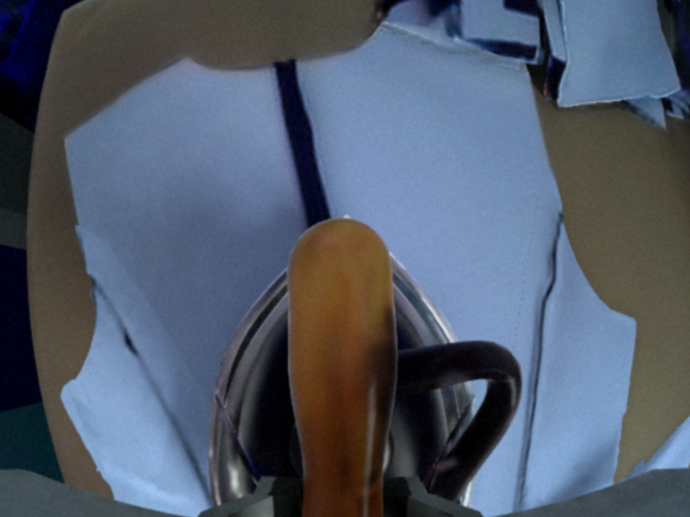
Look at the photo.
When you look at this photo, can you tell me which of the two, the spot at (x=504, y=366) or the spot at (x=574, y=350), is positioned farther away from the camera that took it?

The spot at (x=574, y=350).

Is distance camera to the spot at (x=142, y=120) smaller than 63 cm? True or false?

True.

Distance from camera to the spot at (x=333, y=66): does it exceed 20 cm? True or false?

True.

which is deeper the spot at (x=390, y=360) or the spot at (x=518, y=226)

The spot at (x=518, y=226).

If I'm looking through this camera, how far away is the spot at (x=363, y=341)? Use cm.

9.5 cm.

